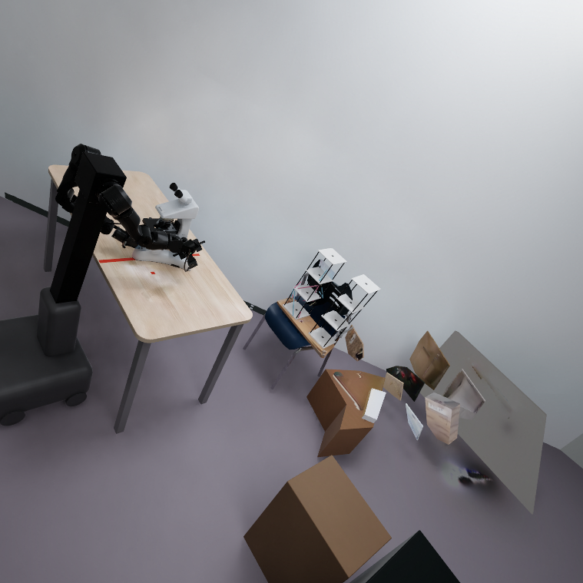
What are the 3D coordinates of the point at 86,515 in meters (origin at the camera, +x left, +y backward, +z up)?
(0.894, -1.813, -0.979)

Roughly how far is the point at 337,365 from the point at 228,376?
93.8cm

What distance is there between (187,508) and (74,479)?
53.4cm

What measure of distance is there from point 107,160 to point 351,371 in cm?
191.1

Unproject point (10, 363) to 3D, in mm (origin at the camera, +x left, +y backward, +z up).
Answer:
(1311, -1940, -338)

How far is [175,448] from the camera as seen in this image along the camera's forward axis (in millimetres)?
2208

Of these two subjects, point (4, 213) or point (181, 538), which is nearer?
point (181, 538)

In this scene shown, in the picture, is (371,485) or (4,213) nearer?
(371,485)

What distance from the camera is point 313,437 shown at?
2632 millimetres

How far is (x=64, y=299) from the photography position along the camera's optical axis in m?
1.919

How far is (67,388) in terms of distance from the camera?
204.6 cm

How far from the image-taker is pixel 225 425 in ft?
7.998

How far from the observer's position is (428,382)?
117.20 inches

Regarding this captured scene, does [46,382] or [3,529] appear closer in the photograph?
[3,529]

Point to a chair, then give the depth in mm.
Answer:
[276,325], 2693 mm

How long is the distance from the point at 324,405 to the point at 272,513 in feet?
3.161

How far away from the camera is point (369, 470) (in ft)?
8.574

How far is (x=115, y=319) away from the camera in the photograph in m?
2.707
